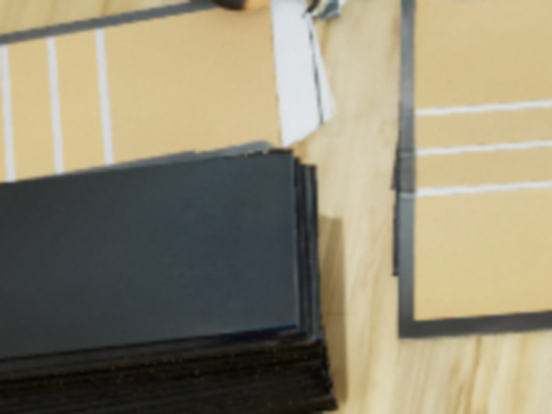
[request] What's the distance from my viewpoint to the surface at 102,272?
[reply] ~13.4 feet.
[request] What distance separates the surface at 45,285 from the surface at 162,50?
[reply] ~1.4 feet.
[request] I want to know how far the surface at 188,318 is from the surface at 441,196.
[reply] ~1.1 feet.
